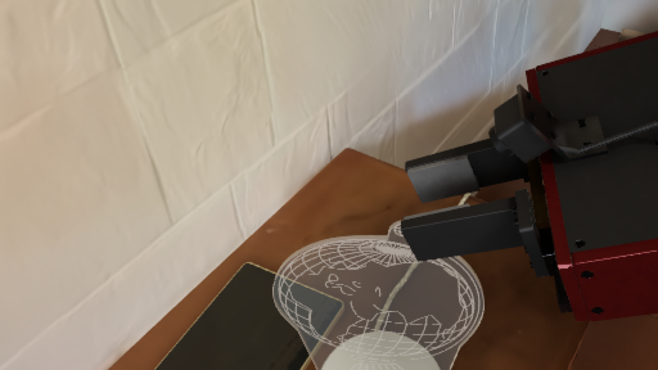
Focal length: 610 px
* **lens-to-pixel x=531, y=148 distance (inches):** 11.5
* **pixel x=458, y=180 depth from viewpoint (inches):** 13.9
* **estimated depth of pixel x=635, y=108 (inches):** 11.7
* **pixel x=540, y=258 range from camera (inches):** 11.5
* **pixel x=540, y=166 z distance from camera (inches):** 12.1
